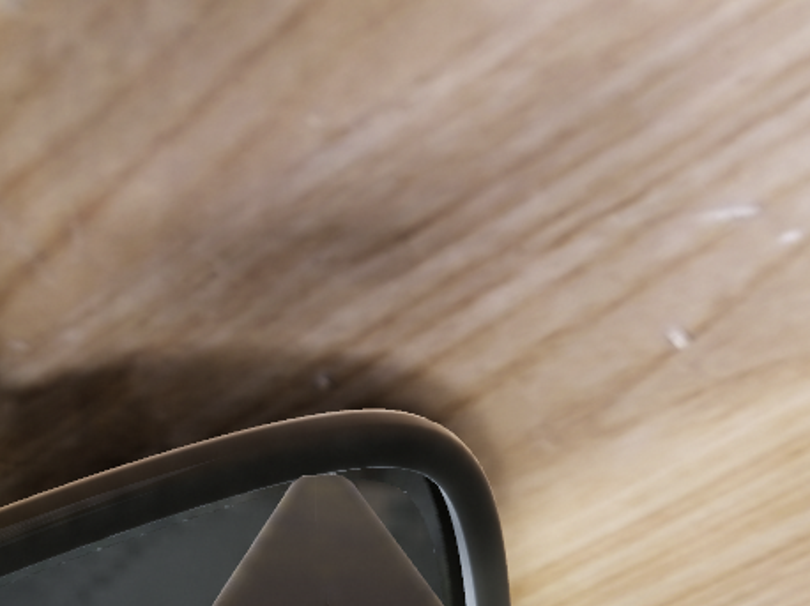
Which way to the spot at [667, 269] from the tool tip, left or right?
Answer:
Right
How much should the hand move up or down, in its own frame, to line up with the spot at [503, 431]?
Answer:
0.045m down
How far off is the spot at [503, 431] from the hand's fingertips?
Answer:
0.098m
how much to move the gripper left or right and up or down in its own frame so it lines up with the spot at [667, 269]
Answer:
0.049m right / 0.013m down
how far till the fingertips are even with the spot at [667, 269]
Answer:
0.075m
